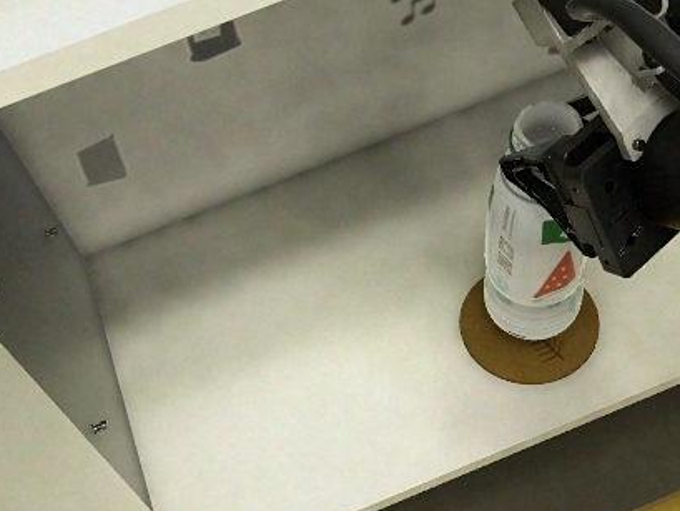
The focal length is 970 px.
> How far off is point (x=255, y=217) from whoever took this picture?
Close to 31.5 inches.
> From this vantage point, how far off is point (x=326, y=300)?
I'd estimate 29.4 inches.
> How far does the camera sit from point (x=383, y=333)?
It's about 28.5 inches away.
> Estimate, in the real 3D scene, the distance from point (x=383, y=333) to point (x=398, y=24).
I'd say 9.1 inches.
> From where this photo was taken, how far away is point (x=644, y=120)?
It's 17.3 inches away.
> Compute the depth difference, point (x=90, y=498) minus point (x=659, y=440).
My estimate is -17.6 inches.
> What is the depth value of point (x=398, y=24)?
Point (x=398, y=24) sits about 28.7 inches away.
